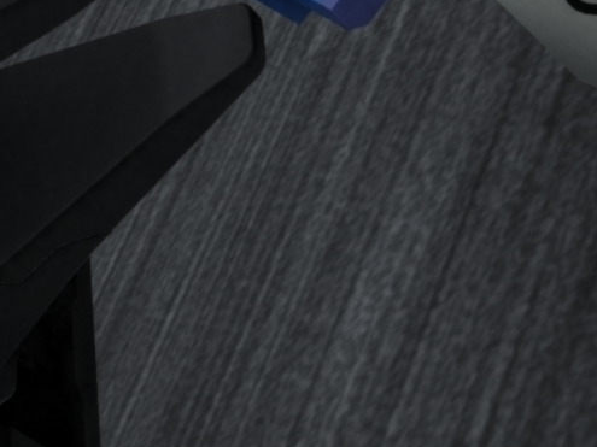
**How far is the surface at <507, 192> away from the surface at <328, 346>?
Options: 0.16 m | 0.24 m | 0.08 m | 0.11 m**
0.24 m

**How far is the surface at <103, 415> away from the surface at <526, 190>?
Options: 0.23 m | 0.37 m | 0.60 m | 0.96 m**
0.60 m

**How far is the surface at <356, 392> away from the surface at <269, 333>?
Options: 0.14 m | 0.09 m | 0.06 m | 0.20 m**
0.20 m

